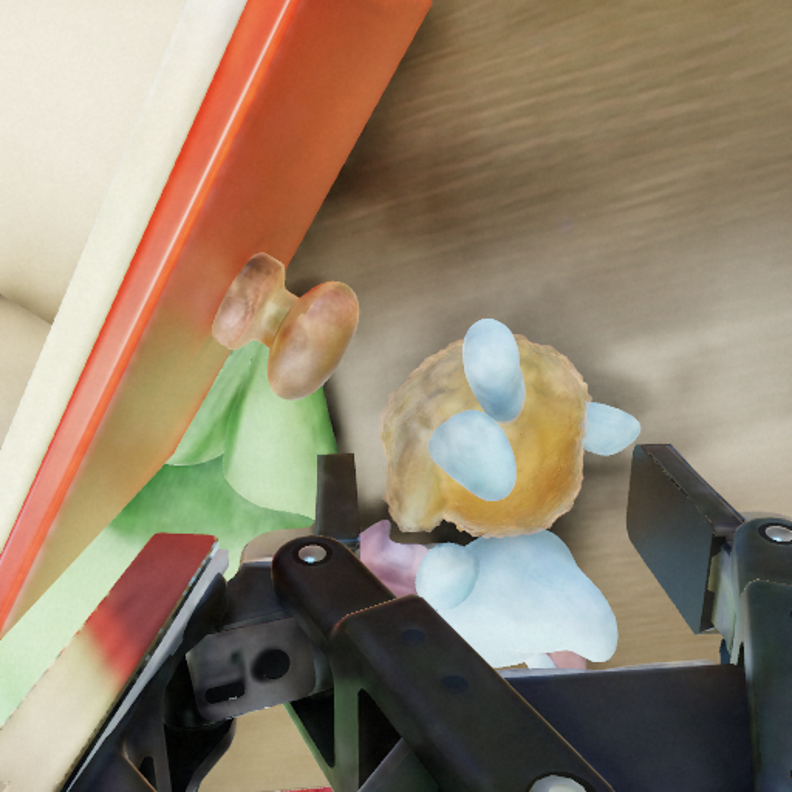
point (580, 68) approach-axis distance ahead of gripper (centimetres)	2.1
point (580, 68) sideways correction (centimetres; positive means left)	-2.0
forward fingertip travel left to point (342, 395) (centimetres)	3.6
